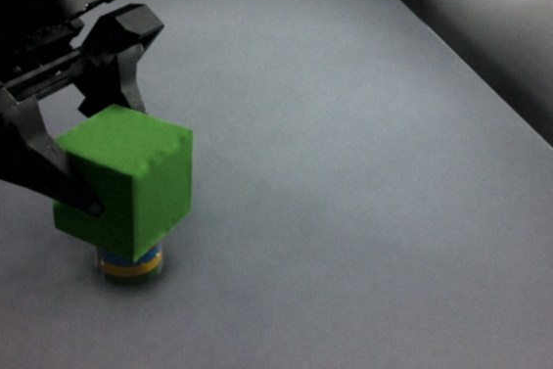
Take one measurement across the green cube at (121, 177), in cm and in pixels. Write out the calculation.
Physical size: about 9.2 cm
Edges: (119, 257), (124, 107)
Apparent size = sqrt((124 - 119)^2 + (257 - 107)^2) = 150 px
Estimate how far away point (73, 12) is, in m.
0.350
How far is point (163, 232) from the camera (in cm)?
40.9
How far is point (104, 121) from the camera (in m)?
0.407
